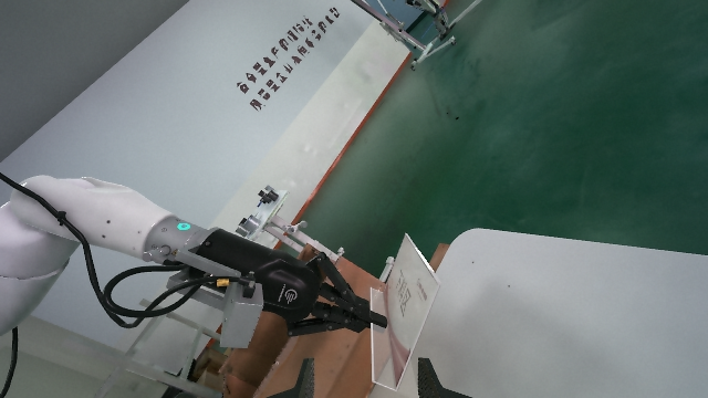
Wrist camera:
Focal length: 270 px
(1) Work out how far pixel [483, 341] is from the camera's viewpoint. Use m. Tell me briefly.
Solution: From where the picture was taken, pixel [483, 341] is about 0.420 metres away.
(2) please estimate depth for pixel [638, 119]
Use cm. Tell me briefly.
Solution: In camera coordinates, pixel [638, 119] has a depth of 120.9 centimetres.
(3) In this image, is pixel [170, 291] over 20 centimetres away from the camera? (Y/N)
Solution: Y
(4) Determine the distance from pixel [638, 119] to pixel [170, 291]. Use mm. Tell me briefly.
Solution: Measured in 3D, the distance from pixel [638, 119] to pixel [170, 291] is 1802 millimetres.
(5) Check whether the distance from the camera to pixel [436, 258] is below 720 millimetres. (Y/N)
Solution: N
